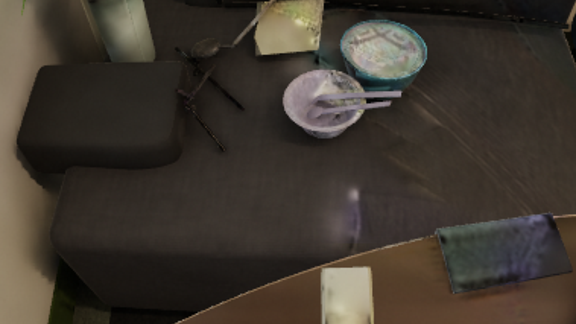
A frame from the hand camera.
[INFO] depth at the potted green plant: 0.969 meters.
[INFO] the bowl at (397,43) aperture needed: 0.108 meters.
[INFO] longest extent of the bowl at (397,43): 0.157 meters.
